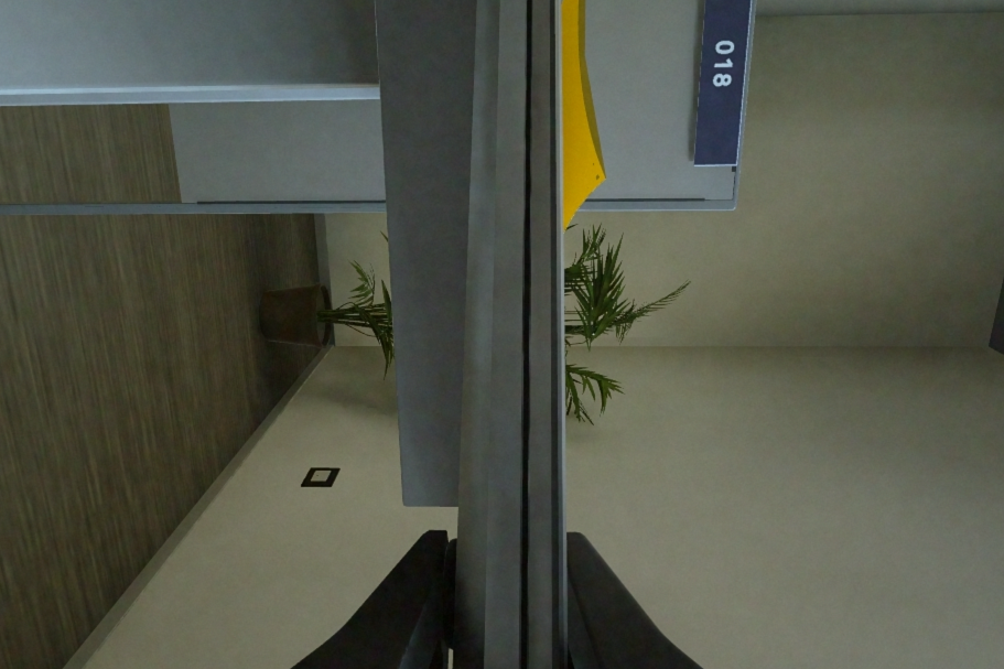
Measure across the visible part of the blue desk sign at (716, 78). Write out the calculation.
Real size ≈ 5.1 cm
Endpoints: (699, 77), (744, 80)
Size in pixels = √((744 - 699)² + (80 - 77)²) = 45 px
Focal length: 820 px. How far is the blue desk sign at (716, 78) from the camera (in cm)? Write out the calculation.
Distance = focal length × real size / size in pixels = 820 × 5.1 / 45 = 92.9 cm
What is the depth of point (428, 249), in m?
0.206
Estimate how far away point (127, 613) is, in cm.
173.3
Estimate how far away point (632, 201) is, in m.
1.000
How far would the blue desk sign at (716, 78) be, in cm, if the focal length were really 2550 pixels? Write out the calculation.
Distance = focal length × real size / size in pixels = 2550 × 5.1 / 45 = 289.0 cm
